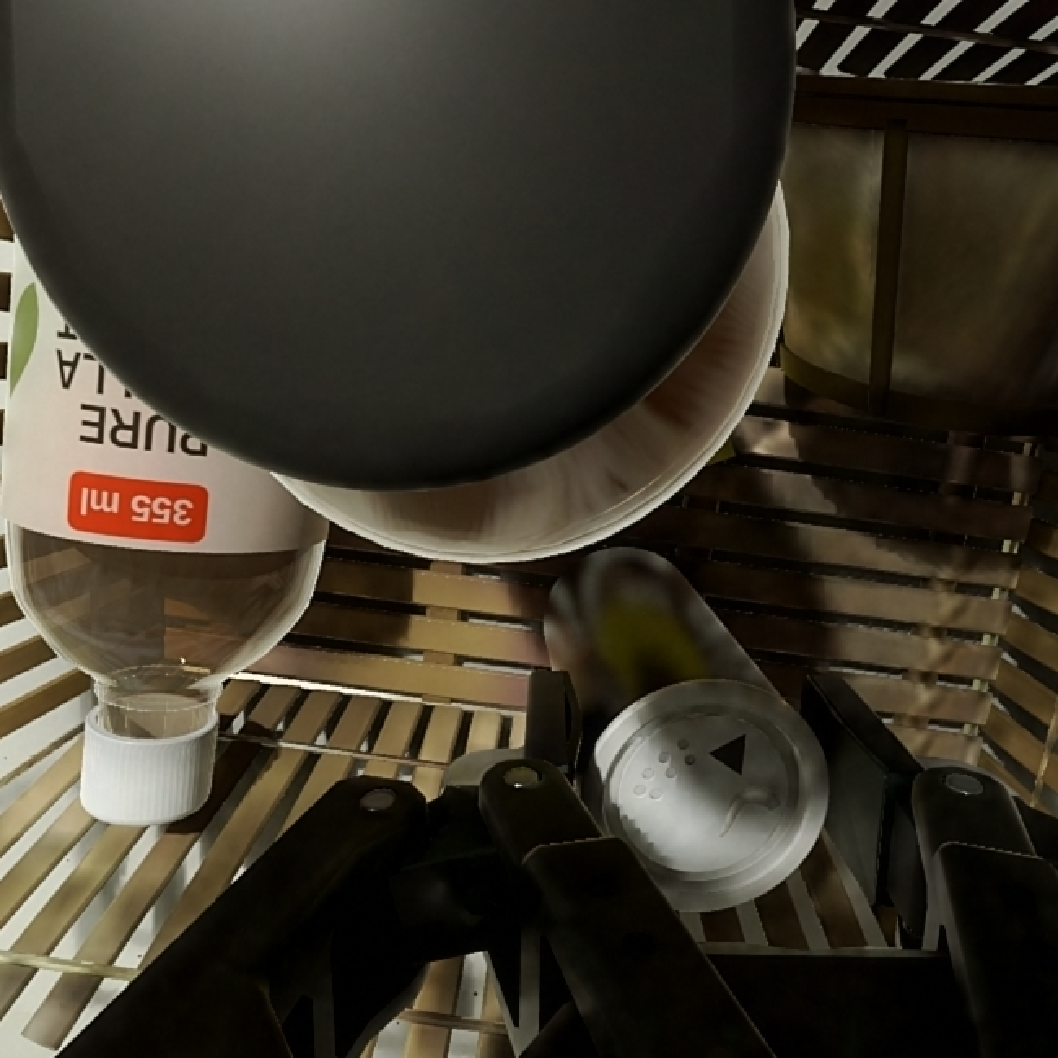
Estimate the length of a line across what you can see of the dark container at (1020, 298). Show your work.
True size ≈ 5.8 cm
Edges: (1013, 435), (1033, 84)
Apparent size = √((1033 − 1013)² + (435 − 84)²) = 352 px
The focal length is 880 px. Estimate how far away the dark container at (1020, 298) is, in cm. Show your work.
Distance from the camera = focal length × true size ÷ apparent size = 880 × 5.8 ÷ 352 = 14.5 cm
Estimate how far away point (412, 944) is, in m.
0.11
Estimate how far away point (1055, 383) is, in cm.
15.2
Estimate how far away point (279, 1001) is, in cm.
8.4
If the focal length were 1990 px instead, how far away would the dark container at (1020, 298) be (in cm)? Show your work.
Distance from the camera = focal length × true size ÷ apparent size = 1990 × 5.8 ÷ 352 = 32.8 cm
